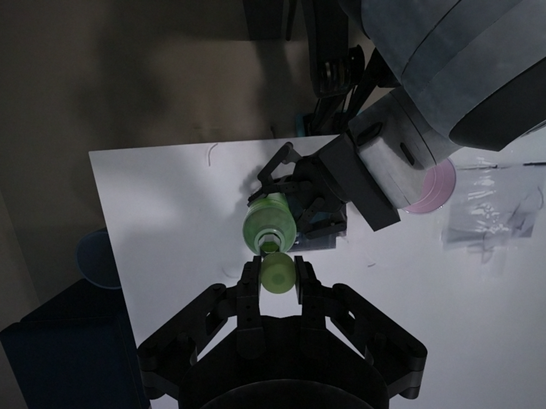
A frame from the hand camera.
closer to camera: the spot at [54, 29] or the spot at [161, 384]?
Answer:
the spot at [161, 384]
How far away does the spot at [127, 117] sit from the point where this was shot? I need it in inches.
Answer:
~43.8 in
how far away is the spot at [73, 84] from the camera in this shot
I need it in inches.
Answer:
~42.4 in
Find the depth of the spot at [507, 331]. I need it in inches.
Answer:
~20.1 in
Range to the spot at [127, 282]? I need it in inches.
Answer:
~18.8 in
